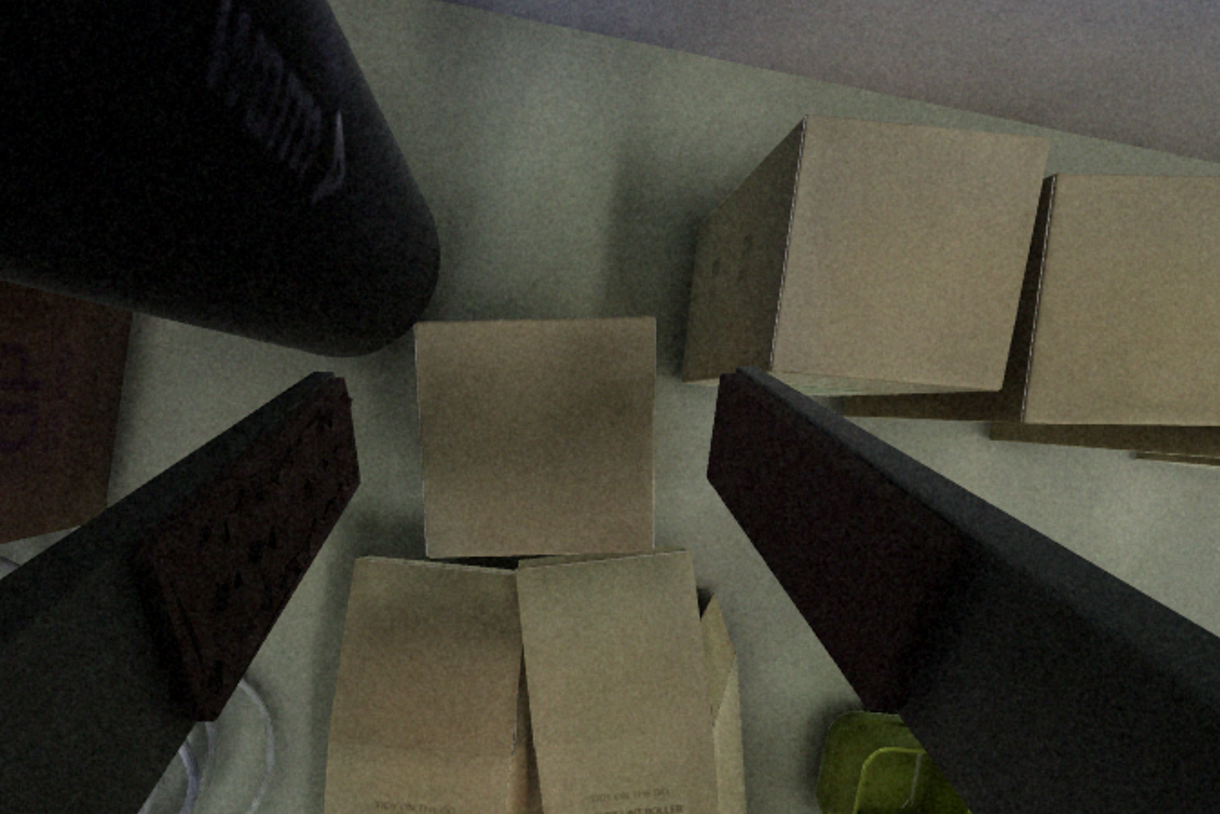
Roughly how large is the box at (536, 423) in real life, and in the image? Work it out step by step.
Actual size ≈ 4.8 cm
Edge pixels: (534, 319), (540, 554)
Size in pixels = √((540 − 534)² + (554 − 319)²) = 235 px
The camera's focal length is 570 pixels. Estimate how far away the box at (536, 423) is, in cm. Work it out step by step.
Depth = focal length × actual size / size in pixels = 570 × 4.8 / 235 = 11.6 cm
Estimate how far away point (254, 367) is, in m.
0.18
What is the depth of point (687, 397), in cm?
18.5
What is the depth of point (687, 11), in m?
0.15
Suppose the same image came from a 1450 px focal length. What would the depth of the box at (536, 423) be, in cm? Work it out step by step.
Depth = focal length × actual size / size in pixels = 1450 × 4.8 / 235 = 29.6 cm
